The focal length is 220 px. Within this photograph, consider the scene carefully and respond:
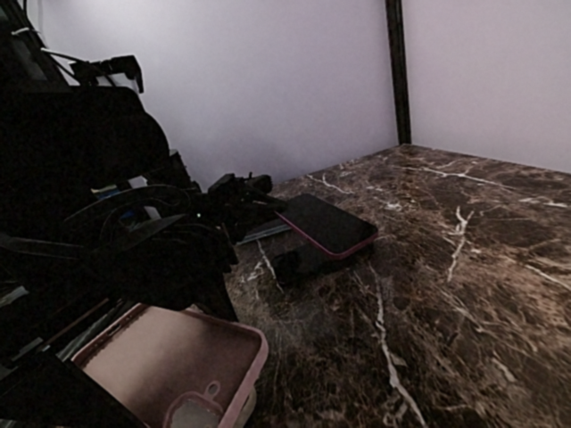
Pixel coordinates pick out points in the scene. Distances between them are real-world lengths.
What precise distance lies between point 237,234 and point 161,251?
0.843 feet

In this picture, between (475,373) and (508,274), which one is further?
(508,274)

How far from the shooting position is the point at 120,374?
0.165 metres

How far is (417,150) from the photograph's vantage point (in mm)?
646

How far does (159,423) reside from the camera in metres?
0.131

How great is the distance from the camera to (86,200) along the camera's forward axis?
0.136 meters

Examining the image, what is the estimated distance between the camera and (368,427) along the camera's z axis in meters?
0.151

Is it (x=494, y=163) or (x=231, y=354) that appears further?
(x=494, y=163)

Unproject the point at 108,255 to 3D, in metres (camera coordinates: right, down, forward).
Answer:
(-0.064, 0.015, 0.080)

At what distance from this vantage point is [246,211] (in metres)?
0.316

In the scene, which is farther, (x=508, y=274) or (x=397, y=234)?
(x=397, y=234)

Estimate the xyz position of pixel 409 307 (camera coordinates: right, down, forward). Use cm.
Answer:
(12.4, 9.3, 21.9)

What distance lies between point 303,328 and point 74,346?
338 mm

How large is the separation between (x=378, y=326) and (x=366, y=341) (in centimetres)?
1.9

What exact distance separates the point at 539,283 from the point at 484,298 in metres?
0.050

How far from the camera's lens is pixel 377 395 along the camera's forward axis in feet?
0.541

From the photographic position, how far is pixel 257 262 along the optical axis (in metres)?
0.372
